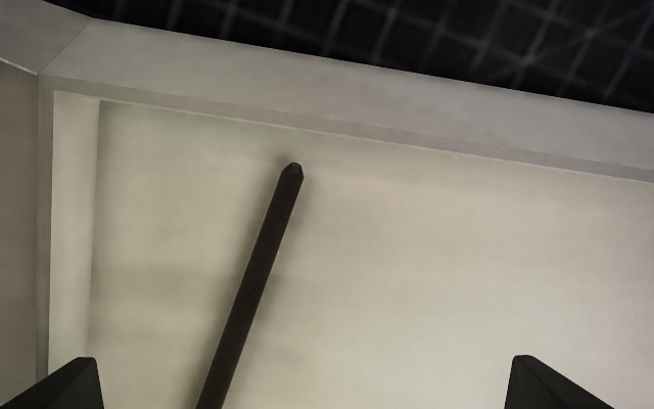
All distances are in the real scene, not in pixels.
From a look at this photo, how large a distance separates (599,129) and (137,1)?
0.299ft

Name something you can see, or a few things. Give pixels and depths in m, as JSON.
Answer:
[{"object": "thin dark rod", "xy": [221, 373], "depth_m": 0.165}]

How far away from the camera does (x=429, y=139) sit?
11.2 cm

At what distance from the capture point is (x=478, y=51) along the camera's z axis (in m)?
0.14

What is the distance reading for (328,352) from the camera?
0.17m

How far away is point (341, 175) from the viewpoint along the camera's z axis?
151 millimetres

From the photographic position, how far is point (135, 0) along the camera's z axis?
134mm

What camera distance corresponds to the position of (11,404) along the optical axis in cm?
8.9

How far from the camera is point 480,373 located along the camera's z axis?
0.18m

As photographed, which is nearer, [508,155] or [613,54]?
[508,155]

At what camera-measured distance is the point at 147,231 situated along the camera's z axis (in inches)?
6.07

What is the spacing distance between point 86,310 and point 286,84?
75 millimetres

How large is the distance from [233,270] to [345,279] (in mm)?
26

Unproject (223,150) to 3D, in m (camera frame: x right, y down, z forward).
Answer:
(-0.022, -0.011, 0.147)

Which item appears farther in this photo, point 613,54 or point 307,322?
point 307,322

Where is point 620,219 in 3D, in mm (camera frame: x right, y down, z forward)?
(67, 3, 161)

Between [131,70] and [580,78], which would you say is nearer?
[131,70]

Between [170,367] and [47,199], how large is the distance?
73mm
